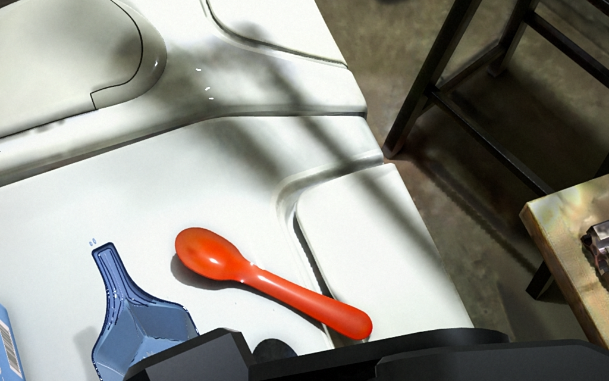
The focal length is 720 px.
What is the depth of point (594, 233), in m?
0.673
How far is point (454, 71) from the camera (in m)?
1.733
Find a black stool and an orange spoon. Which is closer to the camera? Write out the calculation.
Black stool: pixel (411, 108), depth ≈ 145.0 cm
Orange spoon: pixel (221, 252), depth ≈ 55.1 cm
Depths: 55.1 < 145.0
Closer to the camera: orange spoon
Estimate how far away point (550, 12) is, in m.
1.817
